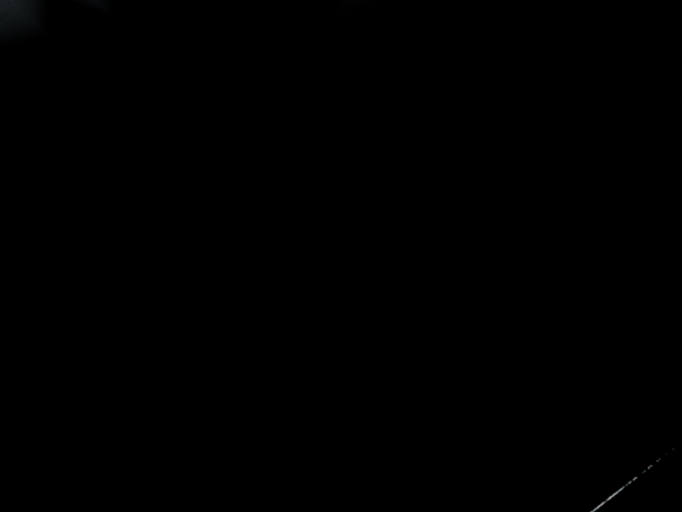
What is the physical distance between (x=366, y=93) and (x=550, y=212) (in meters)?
0.50

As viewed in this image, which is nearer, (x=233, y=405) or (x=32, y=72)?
(x=32, y=72)

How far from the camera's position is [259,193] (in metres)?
1.12

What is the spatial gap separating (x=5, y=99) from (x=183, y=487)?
2.117 ft

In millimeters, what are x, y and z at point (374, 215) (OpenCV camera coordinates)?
(57, -69, 1242)

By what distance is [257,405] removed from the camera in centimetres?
122.1

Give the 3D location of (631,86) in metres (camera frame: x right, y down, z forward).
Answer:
(0.588, -0.342, 1.473)

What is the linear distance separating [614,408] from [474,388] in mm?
468

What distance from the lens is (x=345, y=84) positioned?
45.26 inches

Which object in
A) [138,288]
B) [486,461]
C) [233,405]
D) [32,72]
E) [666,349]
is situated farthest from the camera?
[666,349]

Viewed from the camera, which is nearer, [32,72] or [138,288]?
[32,72]

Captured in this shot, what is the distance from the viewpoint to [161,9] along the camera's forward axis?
98.0 centimetres

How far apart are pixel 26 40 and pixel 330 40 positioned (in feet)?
1.40

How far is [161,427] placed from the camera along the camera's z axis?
114.0cm

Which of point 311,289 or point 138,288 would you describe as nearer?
point 138,288

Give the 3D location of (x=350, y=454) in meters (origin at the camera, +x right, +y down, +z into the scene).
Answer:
(0.018, 0.362, 1.354)

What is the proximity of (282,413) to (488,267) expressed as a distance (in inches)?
18.82

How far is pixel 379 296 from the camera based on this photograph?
129.3cm

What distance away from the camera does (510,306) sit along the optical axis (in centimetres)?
146.4

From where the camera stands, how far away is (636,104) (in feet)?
4.90

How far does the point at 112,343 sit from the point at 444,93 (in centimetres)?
66.8

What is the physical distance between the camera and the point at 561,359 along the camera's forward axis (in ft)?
5.21

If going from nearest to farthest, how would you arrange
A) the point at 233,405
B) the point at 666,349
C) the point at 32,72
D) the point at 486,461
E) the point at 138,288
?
the point at 32,72
the point at 138,288
the point at 233,405
the point at 486,461
the point at 666,349
